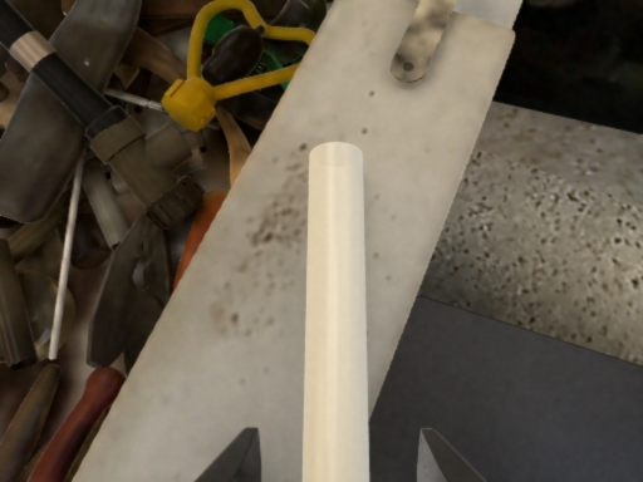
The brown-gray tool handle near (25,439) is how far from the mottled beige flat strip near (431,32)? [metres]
Roughly 0.279 m.

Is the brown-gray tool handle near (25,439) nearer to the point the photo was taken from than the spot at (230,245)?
No.

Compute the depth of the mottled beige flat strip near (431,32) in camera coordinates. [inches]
Roughly 6.8 in.

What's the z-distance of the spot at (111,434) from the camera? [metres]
Roughly 0.134 m.

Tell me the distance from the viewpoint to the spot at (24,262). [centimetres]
Roughly 30.8 cm.

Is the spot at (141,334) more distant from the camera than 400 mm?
No.

